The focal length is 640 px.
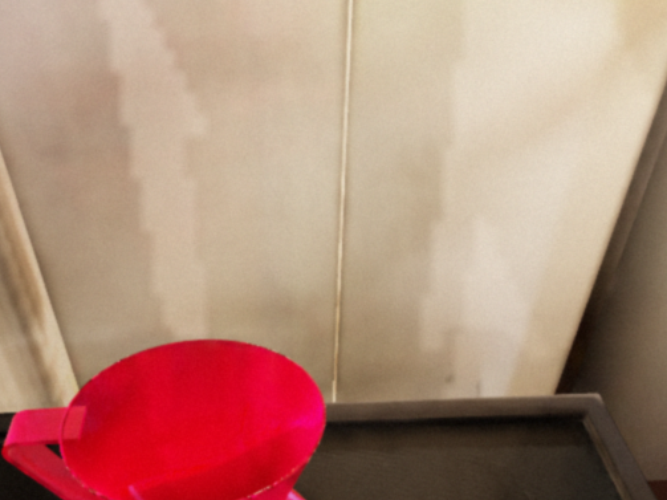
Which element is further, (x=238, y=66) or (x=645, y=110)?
(x=645, y=110)

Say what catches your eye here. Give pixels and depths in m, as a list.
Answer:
- red coffee filter holder (170,435): 0.329 m

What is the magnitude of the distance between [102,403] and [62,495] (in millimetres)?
46

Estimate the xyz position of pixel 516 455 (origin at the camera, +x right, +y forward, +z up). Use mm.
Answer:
(121, 428, -138)

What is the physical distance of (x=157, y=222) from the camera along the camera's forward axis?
2.455 feet

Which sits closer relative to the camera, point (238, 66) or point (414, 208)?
point (238, 66)

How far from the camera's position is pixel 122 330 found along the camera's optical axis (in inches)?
32.90

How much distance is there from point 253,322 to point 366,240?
192mm

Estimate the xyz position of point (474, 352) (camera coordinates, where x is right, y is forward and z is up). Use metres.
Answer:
(0.204, 0.946, -0.151)

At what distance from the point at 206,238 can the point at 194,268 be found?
0.048 metres

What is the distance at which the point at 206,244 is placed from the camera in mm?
775

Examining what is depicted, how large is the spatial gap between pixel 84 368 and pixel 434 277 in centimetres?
49.2

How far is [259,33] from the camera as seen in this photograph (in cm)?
64.3

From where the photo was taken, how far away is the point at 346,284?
84.0 cm

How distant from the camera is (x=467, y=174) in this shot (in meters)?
0.768

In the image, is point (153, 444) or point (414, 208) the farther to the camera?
point (414, 208)

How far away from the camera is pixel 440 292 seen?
87.0 centimetres

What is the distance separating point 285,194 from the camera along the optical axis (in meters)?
0.750
